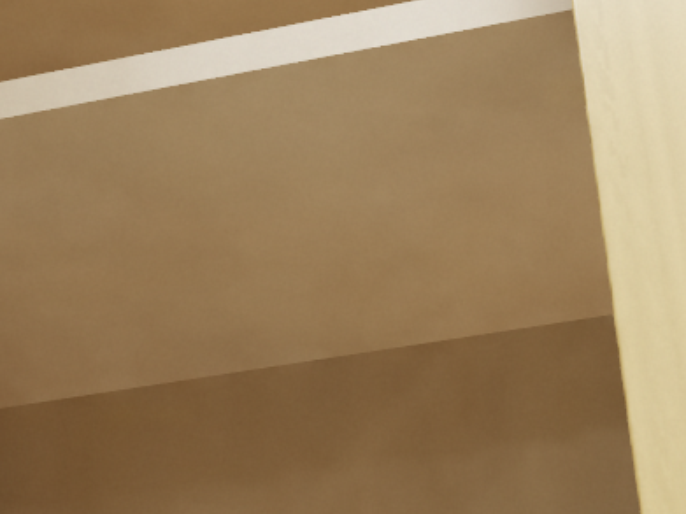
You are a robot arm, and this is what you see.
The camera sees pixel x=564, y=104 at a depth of 58 cm.
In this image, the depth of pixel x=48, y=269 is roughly 71 cm.
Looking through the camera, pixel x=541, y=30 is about 54 cm away.
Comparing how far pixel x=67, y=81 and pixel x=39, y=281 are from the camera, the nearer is pixel x=67, y=81.
